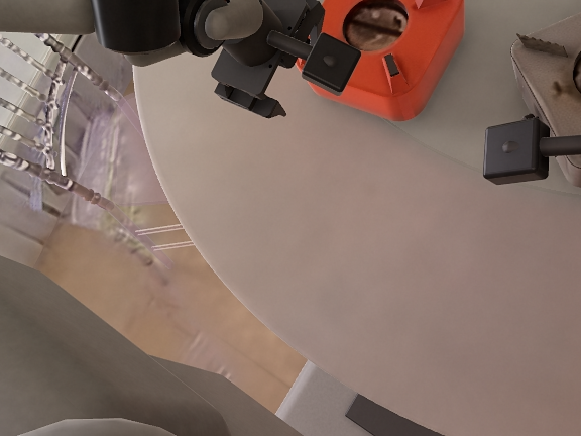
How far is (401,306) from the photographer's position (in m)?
0.703

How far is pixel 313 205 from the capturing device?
78.7 centimetres

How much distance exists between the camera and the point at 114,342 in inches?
11.73

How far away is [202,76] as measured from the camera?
3.047ft

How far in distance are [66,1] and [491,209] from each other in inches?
19.96

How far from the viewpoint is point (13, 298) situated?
0.262 metres

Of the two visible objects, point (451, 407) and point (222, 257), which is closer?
point (451, 407)

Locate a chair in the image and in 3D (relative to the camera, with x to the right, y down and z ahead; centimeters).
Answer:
(134, 156), at (-35.7, -14.0, 136.9)

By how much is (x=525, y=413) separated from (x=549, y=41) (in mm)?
396

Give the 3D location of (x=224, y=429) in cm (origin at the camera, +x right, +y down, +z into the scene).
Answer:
(-3.2, 10.1, 28.7)

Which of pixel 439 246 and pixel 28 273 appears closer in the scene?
pixel 28 273

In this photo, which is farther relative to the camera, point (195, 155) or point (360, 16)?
point (195, 155)

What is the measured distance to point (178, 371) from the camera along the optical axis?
1.610 feet

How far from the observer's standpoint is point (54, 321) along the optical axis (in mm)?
266

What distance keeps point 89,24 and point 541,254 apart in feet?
1.704

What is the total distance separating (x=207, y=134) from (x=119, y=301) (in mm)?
996

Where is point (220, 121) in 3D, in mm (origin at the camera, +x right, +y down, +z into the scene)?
(-104, -142, 886)

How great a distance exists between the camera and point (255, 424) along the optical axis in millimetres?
479
